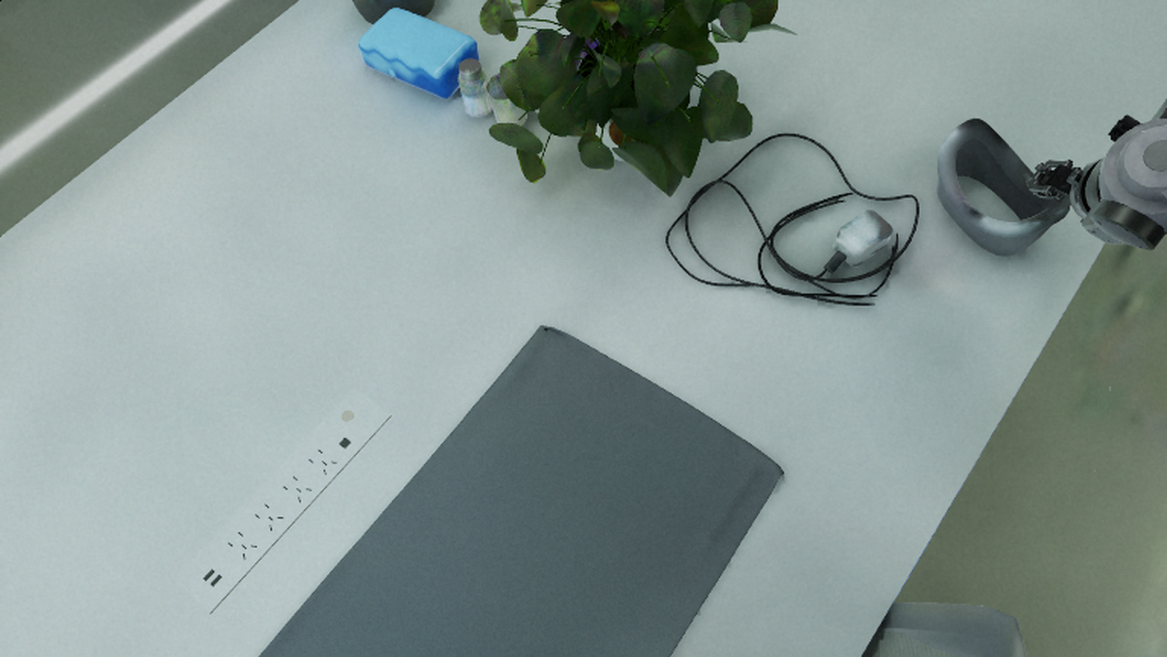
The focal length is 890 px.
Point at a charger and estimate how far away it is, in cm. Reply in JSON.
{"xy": [872, 234], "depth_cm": 108.4}
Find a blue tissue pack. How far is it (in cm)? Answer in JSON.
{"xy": [414, 60], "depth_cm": 126.5}
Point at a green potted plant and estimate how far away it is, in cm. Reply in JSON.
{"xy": [608, 61], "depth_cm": 96.3}
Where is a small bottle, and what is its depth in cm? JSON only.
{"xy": [471, 96], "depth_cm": 123.9}
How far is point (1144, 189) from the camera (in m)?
0.725
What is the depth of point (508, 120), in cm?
124.4
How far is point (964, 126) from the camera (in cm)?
110.6
